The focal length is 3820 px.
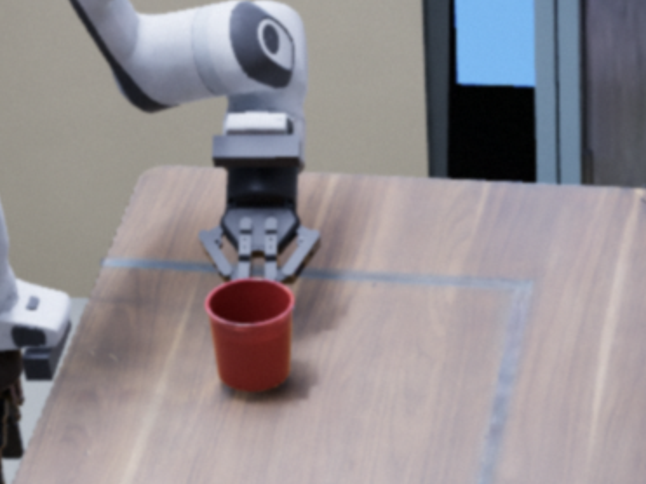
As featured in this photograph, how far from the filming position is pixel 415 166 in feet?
18.259

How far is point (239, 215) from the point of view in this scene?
399.7 cm

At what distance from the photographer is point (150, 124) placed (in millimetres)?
5597

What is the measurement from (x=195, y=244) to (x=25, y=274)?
161.2 cm

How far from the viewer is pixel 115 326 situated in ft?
13.274

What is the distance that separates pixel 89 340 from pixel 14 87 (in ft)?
5.326

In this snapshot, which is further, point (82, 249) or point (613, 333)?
point (82, 249)

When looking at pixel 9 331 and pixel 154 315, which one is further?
pixel 154 315

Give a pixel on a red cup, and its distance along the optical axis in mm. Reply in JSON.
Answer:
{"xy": [267, 324], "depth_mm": 3859}

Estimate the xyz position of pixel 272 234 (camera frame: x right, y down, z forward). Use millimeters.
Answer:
(-53, -8, 3979)

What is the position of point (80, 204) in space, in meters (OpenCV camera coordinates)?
(-0.360, -0.056, 5.687)

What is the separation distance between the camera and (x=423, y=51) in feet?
17.945

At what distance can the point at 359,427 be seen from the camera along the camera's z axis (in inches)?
151.91

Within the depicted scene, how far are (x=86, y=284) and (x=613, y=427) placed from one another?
203.1 cm

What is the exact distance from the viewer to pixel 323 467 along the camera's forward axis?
380.0 cm

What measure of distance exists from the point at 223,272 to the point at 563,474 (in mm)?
443

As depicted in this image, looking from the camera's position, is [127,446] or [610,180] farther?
[610,180]

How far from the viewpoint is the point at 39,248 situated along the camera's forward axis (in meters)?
5.738
